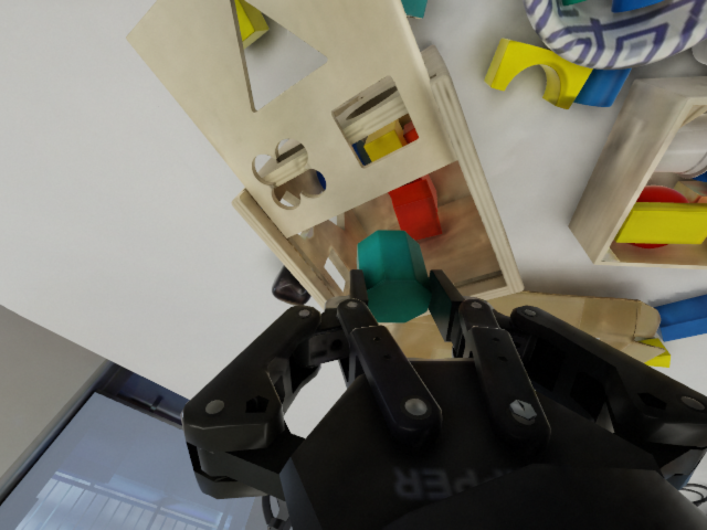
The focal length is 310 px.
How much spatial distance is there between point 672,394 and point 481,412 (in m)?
0.052

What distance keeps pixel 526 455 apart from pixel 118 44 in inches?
15.72

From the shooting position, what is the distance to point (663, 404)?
3.18 inches

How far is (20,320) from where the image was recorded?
139.9cm

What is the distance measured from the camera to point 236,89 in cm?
16.1

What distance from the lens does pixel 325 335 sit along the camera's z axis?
117mm

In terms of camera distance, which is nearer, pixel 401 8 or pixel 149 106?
pixel 401 8

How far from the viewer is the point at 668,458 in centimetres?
7.6

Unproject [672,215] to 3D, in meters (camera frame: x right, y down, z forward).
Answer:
(0.239, -0.037, 0.236)

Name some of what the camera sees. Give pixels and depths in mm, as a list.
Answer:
- flat yellow block [637,223]: 243 mm
- yellow arch block [524,56]: 216 mm
- blue block [682,313]: 346 mm

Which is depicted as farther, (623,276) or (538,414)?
(623,276)

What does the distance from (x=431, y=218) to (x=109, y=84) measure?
331mm

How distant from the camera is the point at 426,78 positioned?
0.146 meters

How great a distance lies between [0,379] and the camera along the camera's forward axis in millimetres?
1267

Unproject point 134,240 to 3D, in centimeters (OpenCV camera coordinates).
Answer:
(-30.4, -3.5, 42.6)

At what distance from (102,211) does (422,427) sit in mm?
490

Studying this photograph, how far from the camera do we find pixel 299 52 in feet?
0.845

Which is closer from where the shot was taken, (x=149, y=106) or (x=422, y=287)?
(x=422, y=287)
